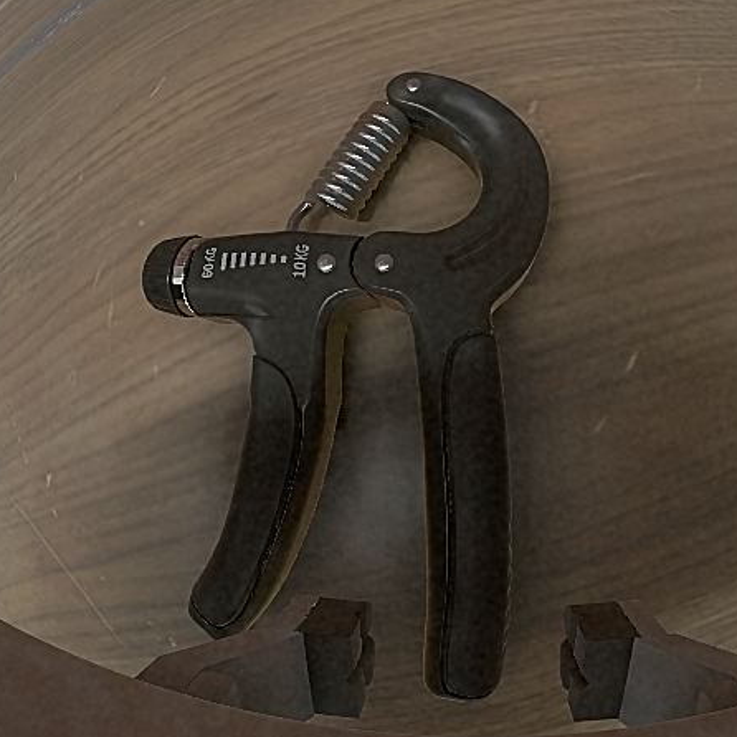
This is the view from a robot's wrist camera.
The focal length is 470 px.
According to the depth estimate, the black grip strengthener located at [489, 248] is 9.6 centimetres from the camera.
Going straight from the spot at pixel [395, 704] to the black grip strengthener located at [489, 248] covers 13.0 centimetres.
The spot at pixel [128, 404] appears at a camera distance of 13.5 centimetres.
